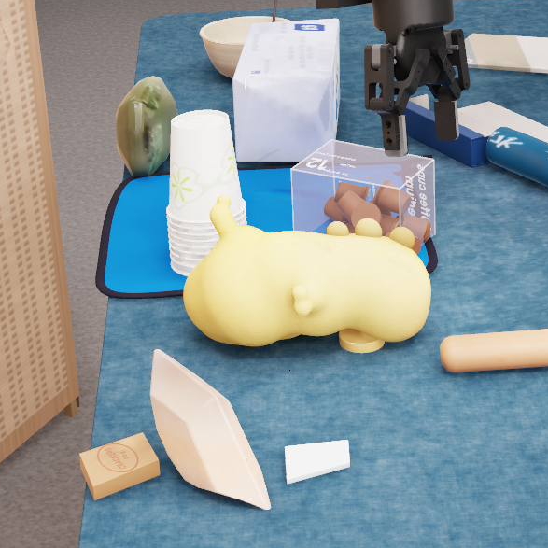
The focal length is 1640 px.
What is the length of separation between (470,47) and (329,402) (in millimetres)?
928

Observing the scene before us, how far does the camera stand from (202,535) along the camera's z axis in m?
1.147

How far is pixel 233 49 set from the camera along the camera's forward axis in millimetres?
2007

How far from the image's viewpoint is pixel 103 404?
4.344 ft

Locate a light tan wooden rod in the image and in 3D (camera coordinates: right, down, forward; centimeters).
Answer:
(507, 344), at (18.9, 5.7, 132.9)

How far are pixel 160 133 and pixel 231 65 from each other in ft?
0.962

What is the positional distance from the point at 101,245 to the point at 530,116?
1.860 feet

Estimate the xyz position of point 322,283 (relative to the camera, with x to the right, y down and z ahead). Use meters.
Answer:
(0.039, 0.008, 1.329)

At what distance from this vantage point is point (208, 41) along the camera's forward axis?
2.026 meters

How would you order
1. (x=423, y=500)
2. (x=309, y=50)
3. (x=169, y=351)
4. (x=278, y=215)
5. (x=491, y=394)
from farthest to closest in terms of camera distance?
(x=309, y=50) → (x=278, y=215) → (x=169, y=351) → (x=491, y=394) → (x=423, y=500)

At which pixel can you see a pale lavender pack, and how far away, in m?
[269, 72], 1.755 m

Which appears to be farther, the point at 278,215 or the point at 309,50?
the point at 309,50

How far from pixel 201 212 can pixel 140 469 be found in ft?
1.169

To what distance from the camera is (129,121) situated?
1.741m

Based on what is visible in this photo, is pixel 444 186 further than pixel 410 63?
Yes

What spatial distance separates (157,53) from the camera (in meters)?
2.185

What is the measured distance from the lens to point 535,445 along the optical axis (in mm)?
1233

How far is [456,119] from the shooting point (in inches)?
61.64

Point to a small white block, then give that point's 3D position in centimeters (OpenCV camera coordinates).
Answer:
(301,458), at (2.0, 13.8, 122.3)

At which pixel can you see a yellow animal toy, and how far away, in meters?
[317,282], 1.327 meters

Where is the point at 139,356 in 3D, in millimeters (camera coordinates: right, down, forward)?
(-115, 70, 1398)

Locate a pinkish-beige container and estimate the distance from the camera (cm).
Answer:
(177,406), 118.5 cm
